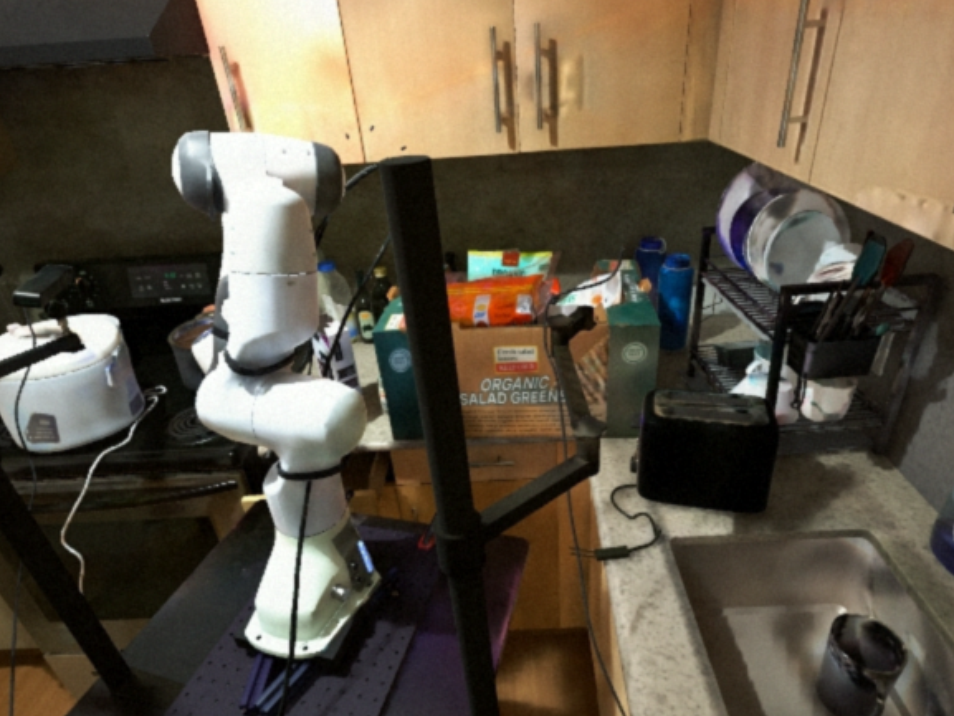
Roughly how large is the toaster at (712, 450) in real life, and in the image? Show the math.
Real size ≈ 24.1 cm
Endpoints: (638, 444), (776, 456)
Size in the image = √((776 - 638)² + (456 - 444)²) = 139 px
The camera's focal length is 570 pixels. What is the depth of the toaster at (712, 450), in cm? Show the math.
Depth = focal length · real size / size in the image = 570 · 24.1 / 139 = 98.8 cm
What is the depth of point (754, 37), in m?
1.054
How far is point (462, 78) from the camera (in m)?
1.263
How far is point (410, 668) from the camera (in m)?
0.873
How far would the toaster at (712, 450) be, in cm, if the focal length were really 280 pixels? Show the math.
Depth = focal length · real size / size in the image = 280 · 24.1 / 139 = 48.5 cm
